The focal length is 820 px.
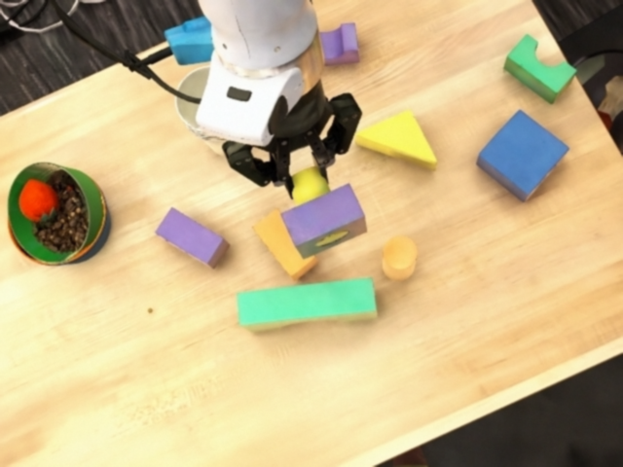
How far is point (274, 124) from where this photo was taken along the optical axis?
66.3 cm

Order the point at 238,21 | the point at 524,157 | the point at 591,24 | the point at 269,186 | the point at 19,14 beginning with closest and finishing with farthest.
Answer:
the point at 238,21
the point at 524,157
the point at 269,186
the point at 591,24
the point at 19,14

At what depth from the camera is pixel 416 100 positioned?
102.2cm

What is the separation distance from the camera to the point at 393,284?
3.191 ft

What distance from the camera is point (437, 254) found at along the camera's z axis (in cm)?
97.6

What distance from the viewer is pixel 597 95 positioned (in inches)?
66.09

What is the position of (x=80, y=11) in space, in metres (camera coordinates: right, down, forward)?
(-0.622, -0.599, 2.208)

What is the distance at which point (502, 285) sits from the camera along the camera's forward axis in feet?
3.150

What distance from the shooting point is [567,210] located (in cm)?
97.3

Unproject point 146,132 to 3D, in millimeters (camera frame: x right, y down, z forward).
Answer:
(-210, -128, 1047)

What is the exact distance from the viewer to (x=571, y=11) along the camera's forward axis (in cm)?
206.5

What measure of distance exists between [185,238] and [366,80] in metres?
0.303

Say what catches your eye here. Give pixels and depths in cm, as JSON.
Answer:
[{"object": "green bowl", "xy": [32, 246], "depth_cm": 98.2}, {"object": "small green arch block", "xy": [554, 79], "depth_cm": 97.1}, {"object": "orange cylindrical block", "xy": [406, 251], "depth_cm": 90.2}, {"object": "blue block", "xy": [528, 167], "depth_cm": 94.9}, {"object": "purple rectangular block", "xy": [171, 232], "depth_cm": 97.3}, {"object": "large green arch block", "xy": [294, 305], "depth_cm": 90.2}]

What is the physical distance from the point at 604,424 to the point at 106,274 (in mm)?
1295

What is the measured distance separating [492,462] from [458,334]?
1015mm

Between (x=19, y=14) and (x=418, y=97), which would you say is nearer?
(x=418, y=97)

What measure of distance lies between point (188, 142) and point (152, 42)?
1.222 metres

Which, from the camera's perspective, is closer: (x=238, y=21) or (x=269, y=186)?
(x=238, y=21)
